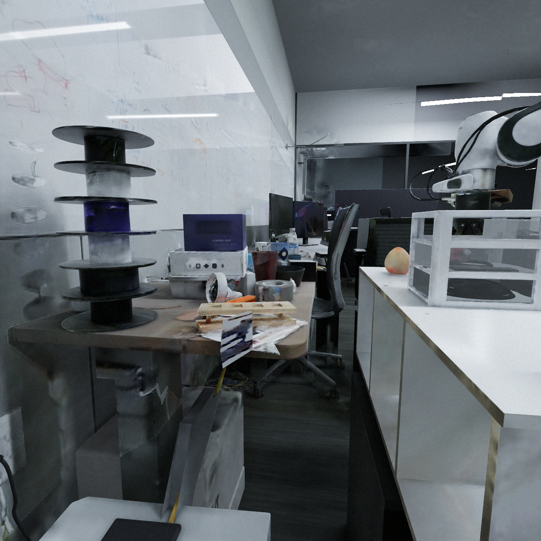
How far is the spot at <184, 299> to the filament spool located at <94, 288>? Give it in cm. About 30.7 cm, straight-line.
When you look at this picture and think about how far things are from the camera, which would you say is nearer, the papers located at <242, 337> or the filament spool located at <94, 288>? The papers is the nearer one.
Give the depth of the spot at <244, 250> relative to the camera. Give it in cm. About 103.7 cm.
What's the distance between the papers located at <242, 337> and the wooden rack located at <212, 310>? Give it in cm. That's roughly 11.9 cm.
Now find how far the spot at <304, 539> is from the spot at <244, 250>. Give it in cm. Roughly 93.5 cm in a straight line.
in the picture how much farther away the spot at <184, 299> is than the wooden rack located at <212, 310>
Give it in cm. The spot at <184, 299> sits 30.7 cm further back.
